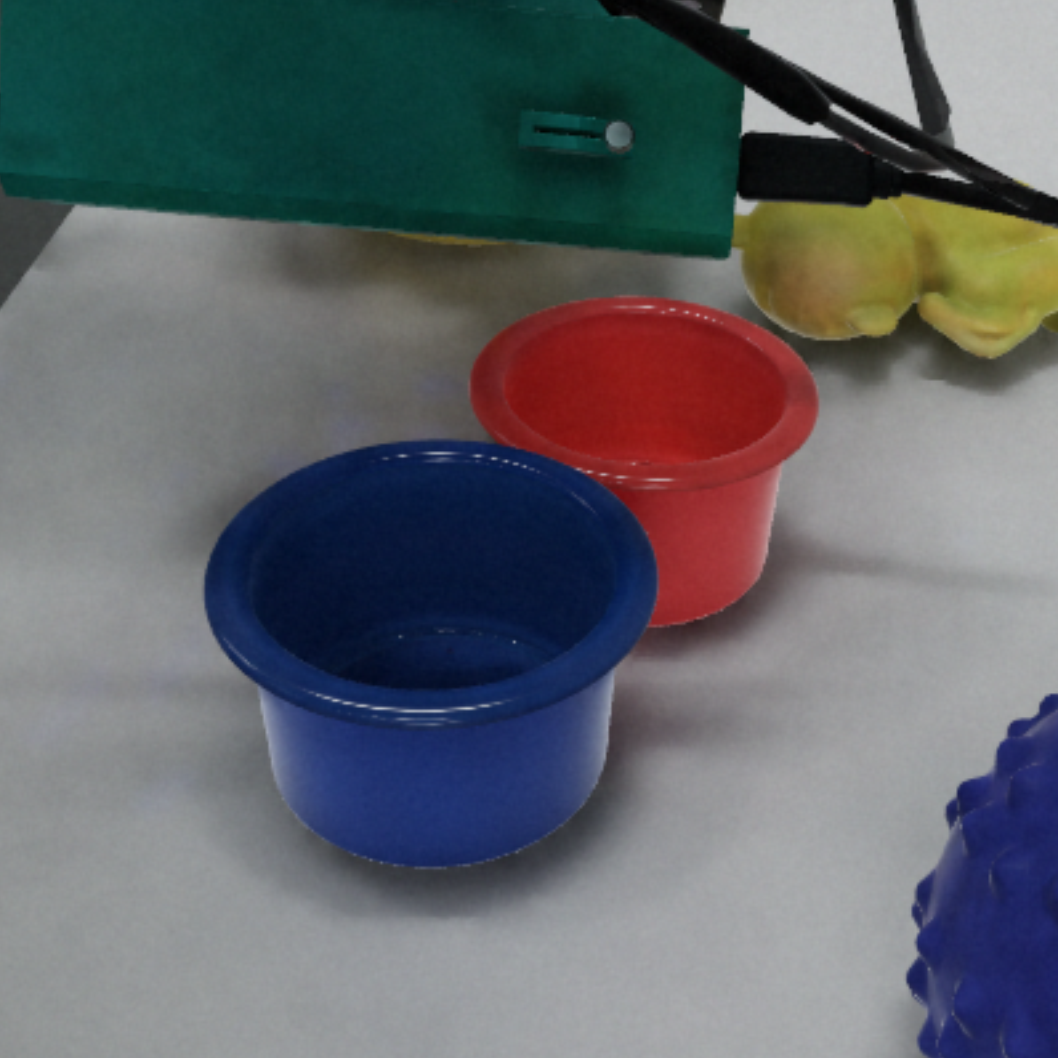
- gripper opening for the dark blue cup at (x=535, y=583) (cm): 7
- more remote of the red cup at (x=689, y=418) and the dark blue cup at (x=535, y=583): red cup
